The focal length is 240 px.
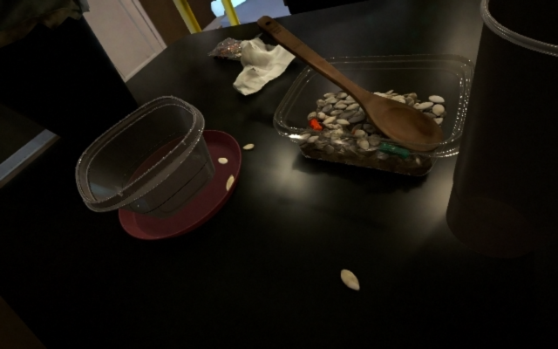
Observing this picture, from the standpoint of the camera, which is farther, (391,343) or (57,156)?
(57,156)

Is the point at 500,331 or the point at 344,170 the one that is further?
the point at 344,170

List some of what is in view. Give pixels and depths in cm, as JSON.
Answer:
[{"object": "brown wooden spoon", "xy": [389, 112], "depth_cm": 25.7}, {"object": "round shallow tray", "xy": [186, 222], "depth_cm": 30.2}, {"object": "clear empty plastic container", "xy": [129, 176], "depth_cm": 35.0}, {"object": "white crumpled paper towel", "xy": [245, 82], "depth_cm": 44.7}]

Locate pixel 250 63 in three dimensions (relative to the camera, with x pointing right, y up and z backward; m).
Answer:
(-0.056, 0.220, -0.473)

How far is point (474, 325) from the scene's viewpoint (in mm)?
168

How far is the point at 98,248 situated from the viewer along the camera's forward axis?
0.325m

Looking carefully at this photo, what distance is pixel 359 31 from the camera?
0.485 meters

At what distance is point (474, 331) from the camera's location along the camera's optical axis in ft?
0.547

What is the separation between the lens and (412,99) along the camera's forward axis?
0.943 feet

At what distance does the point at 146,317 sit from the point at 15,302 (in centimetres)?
21.7

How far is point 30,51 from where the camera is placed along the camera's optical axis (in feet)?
1.238

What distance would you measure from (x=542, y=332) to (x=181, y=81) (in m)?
0.694

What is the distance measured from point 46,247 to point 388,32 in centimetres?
67.4

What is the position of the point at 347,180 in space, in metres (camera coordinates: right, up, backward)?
(0.078, -0.006, -0.274)

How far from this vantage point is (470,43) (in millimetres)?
360

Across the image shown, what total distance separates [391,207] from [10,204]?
2.239 ft

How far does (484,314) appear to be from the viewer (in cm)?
17.0

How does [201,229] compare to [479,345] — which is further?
[201,229]
